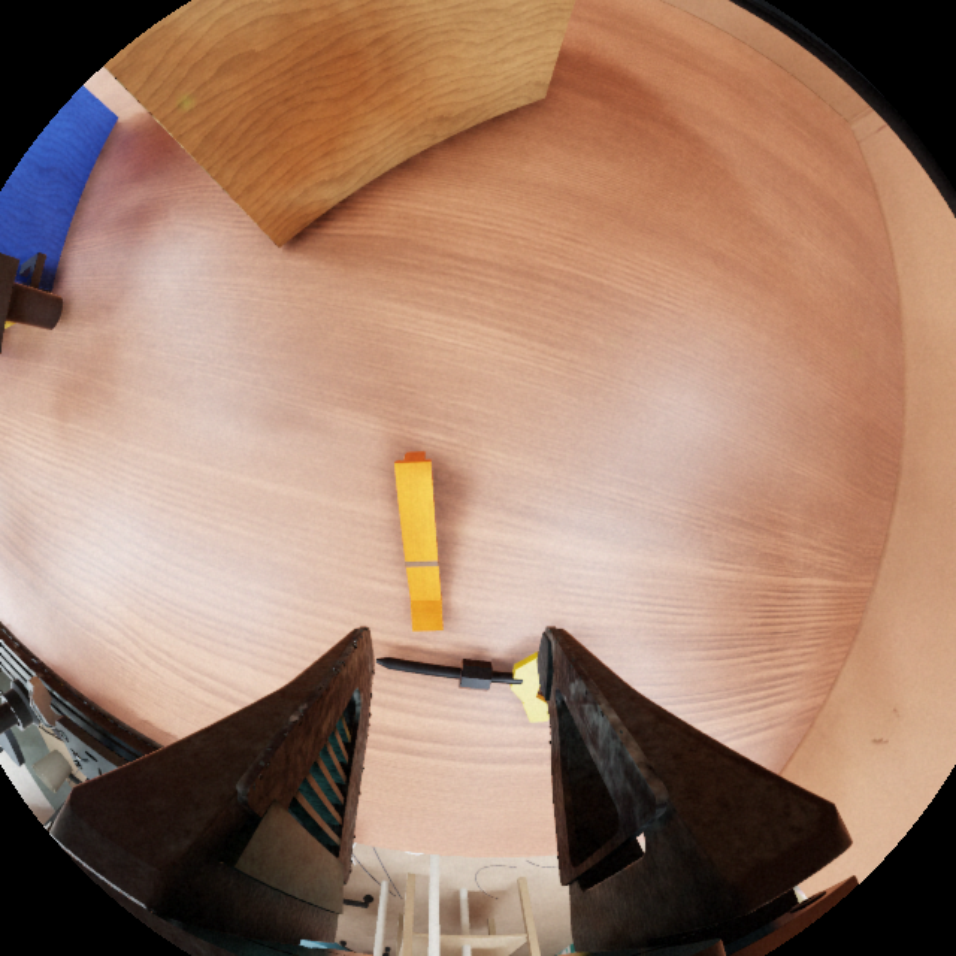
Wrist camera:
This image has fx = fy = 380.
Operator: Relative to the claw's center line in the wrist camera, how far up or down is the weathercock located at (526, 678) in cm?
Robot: down: 7.5 cm
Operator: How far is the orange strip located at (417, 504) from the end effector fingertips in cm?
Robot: about 6.8 cm
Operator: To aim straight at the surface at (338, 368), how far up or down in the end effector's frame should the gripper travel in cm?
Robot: up: 6.2 cm
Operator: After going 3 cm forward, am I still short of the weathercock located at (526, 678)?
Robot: yes
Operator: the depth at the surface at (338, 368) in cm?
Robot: about 15.4 cm
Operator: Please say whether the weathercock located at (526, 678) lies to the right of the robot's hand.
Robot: yes
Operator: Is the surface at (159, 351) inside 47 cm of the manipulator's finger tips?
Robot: yes
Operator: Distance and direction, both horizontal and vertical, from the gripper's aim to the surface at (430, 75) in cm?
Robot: left: 1.1 cm, then up: 19.1 cm
